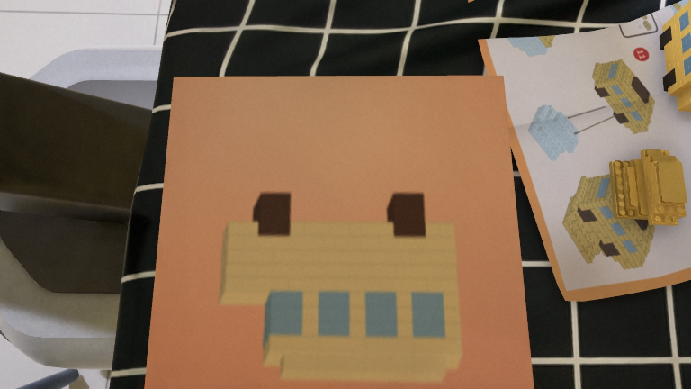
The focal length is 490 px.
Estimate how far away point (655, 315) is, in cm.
22.1
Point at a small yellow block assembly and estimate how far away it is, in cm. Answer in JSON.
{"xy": [634, 186], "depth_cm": 22.5}
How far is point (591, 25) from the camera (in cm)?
25.4
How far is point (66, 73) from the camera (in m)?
0.741
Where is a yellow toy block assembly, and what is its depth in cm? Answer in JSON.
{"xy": [662, 192], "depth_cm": 21.5}
